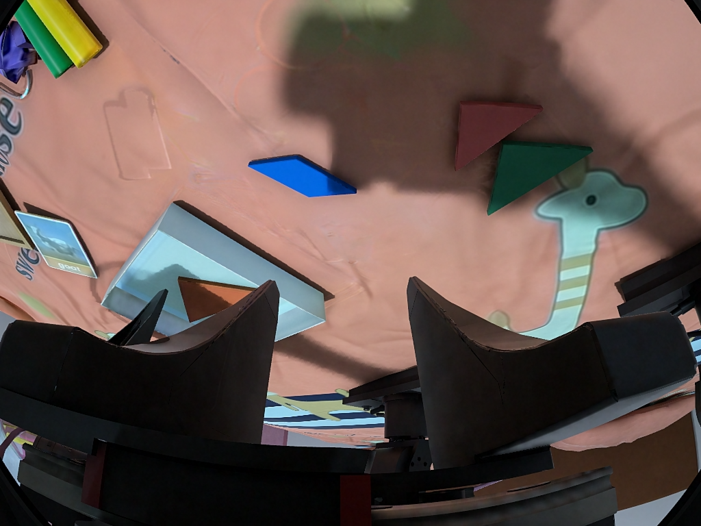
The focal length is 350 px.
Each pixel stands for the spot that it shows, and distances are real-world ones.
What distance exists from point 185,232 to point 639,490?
2041mm

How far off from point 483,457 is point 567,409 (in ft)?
0.130

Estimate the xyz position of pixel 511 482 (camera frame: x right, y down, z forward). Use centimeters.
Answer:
(79.7, 108.4, 135.4)

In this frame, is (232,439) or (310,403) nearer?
(232,439)

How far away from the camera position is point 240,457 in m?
0.027

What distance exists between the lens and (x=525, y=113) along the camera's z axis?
15.0 centimetres

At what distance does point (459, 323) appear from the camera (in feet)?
0.294

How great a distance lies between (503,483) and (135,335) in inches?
70.76

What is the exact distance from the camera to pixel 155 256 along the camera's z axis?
26.6 centimetres

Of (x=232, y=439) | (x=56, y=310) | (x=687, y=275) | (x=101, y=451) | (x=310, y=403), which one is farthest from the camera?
(x=310, y=403)

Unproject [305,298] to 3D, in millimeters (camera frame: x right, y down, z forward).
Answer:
(-38, 30, 292)

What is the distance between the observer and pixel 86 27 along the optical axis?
105mm

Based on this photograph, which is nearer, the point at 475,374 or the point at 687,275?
the point at 475,374

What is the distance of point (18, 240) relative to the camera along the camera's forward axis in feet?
0.804

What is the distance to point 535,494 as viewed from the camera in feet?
0.094

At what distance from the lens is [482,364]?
67 millimetres

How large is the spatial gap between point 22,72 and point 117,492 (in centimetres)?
23.5
